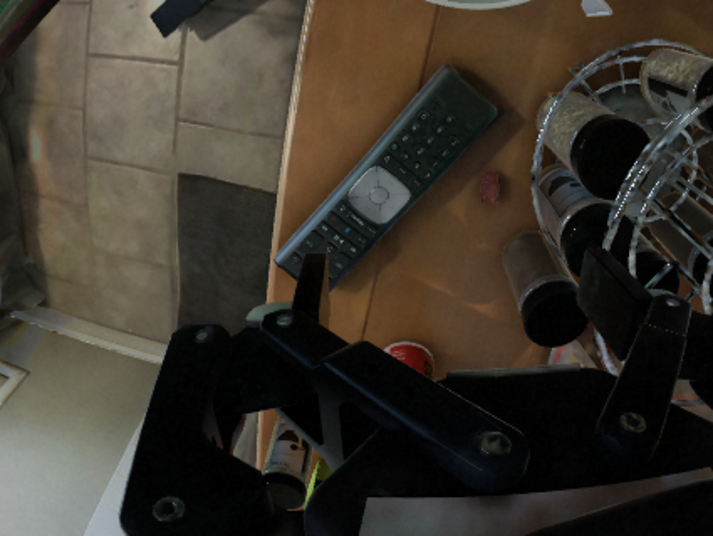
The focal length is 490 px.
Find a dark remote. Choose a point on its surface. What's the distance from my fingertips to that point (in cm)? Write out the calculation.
Where the fingertips would meet: at (454, 259), depth ~ 17.1 cm
Dark remote: at (391, 182), depth ~ 32.6 cm
Forward = object depth - fingertip depth = 32.6 - 17.1 = 15.5 cm
Right of the fingertips ~ -2.0 cm
Down from the fingertips ~ -4.4 cm
Total distance = sqrt(forward**2 + right**2 + down**2) = sqrt(15.5**2 + (-2.0)**2 + (-4.4)**2) = 16.2 cm
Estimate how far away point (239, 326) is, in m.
1.515
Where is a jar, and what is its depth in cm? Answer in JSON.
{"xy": [666, 84], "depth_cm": 26.1}
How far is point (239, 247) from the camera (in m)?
1.387
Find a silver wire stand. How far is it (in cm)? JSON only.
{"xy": [616, 99], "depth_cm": 31.5}
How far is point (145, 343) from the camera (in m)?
1.546
